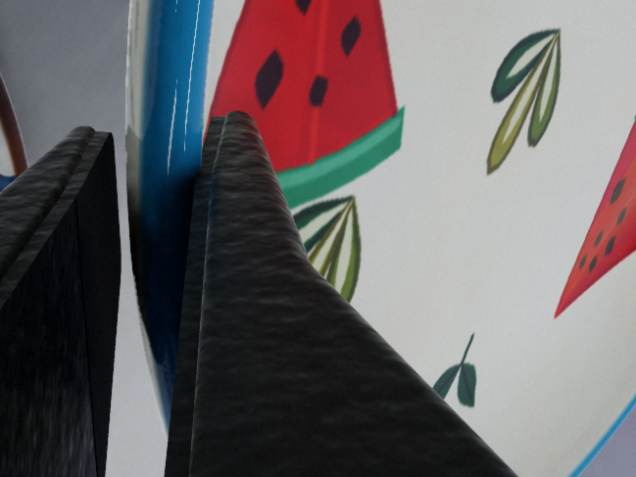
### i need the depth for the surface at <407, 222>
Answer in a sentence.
It's about 14.5 centimeters away.

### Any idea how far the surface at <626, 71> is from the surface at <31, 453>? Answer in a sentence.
That's roughly 13.2 centimeters.

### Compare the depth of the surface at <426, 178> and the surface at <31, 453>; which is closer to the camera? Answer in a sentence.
The surface at <31, 453> sits closer.

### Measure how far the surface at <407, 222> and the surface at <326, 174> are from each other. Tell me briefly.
Around 2.2 centimeters.

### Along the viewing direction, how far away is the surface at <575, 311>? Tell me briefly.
Close to 21.0 centimeters.

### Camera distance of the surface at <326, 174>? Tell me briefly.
Somewhere near 12.5 centimeters.

